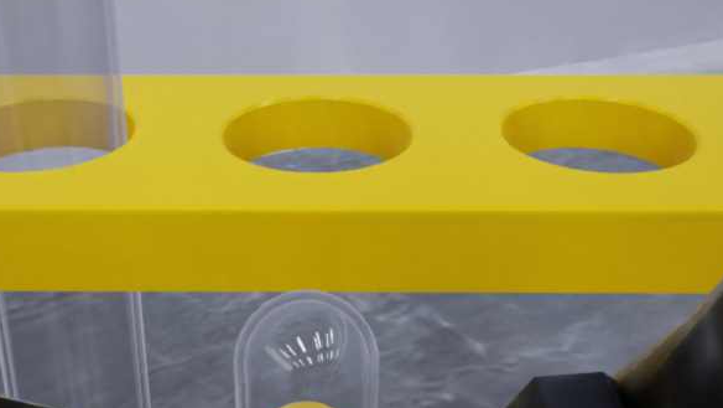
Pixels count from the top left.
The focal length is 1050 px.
What's nearer the camera in this picture, the clear glass tube located at 285,349 or point 422,70? The clear glass tube located at 285,349.
How far from the camera would you say point 620,179 is? [centimetres] 11.0 centimeters.
Depth estimate for point 290,211, please. [centimetres] 10.3 centimeters.
For this photo, is point 473,225 or point 400,123 closer to the camera? Point 473,225.
Give the depth of point 599,205 relative to the camera. [centimetres] 10.4 centimeters.
Point 662,78 closer than 8.7 centimeters to the lens? No.
